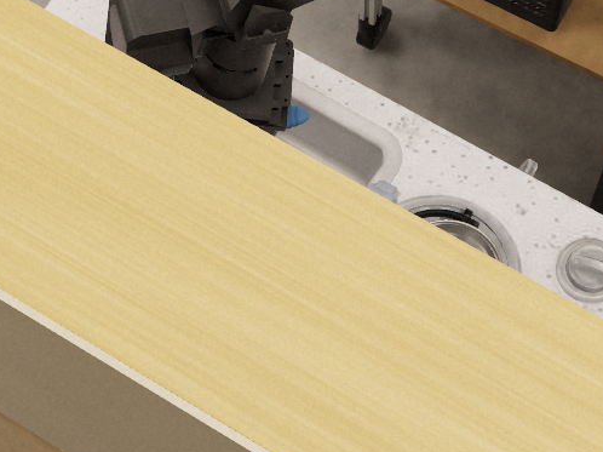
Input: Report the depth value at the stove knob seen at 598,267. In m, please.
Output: approx. 1.45m
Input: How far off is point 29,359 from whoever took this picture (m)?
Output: approx. 1.13m
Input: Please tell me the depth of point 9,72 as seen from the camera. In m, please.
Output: approx. 1.05m
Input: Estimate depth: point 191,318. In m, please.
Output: approx. 1.00m
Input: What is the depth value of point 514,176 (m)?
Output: approx. 1.50m
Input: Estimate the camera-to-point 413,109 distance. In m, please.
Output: approx. 2.19m
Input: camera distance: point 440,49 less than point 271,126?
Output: no
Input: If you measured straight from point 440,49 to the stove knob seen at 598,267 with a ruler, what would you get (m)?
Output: approx. 0.80m
